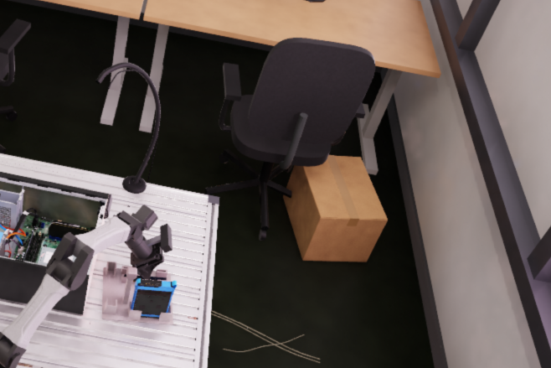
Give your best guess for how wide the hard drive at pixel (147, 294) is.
about 0.11 metres
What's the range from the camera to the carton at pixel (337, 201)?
about 3.64 metres
